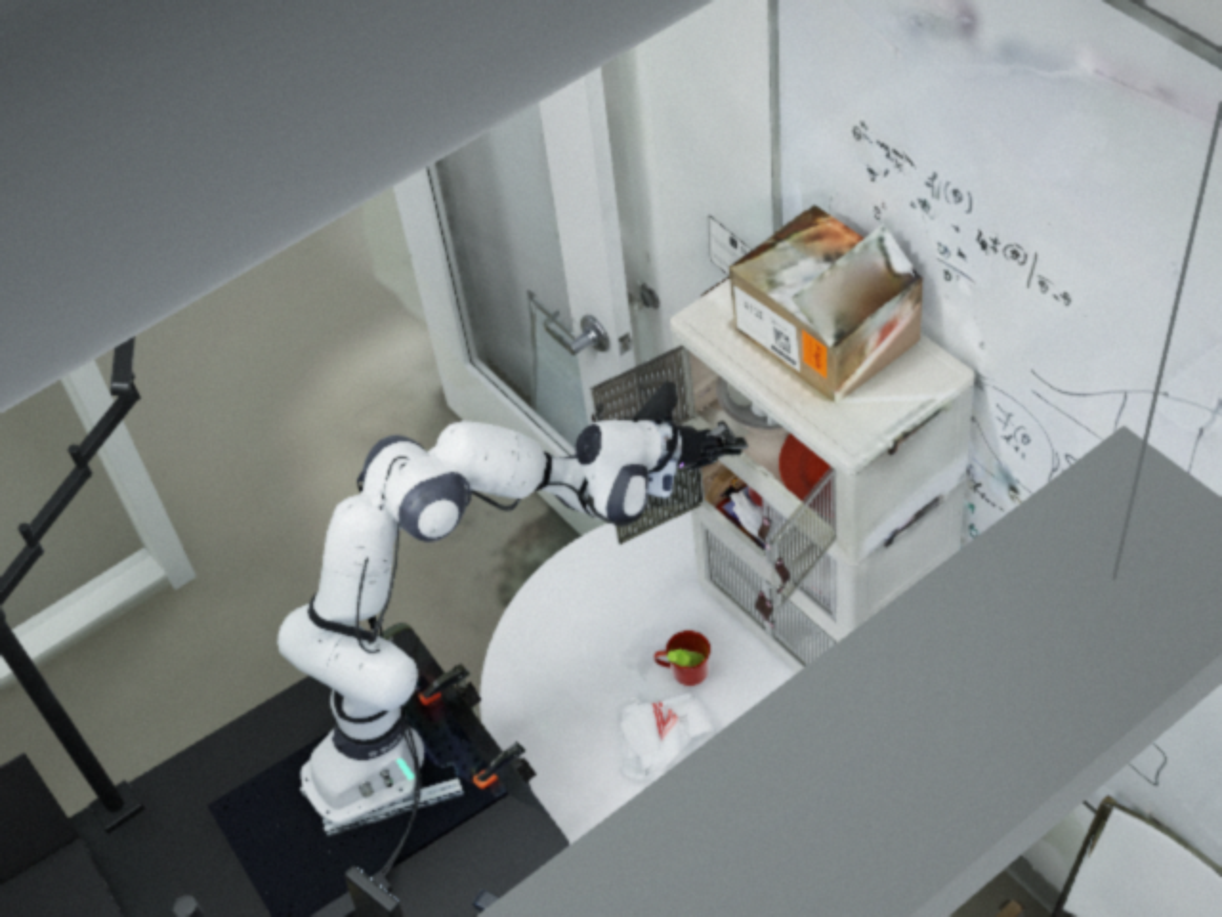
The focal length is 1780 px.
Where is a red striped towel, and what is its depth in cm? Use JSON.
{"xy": [669, 721], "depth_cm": 355.7}
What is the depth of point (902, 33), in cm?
270.5
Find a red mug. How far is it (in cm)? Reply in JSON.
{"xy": [686, 675], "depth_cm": 362.3}
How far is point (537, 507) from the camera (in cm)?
492.3
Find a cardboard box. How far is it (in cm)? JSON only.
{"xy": [823, 281], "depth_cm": 293.4}
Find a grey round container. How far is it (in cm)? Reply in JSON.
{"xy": [741, 411], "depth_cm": 339.1}
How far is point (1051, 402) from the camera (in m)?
2.92
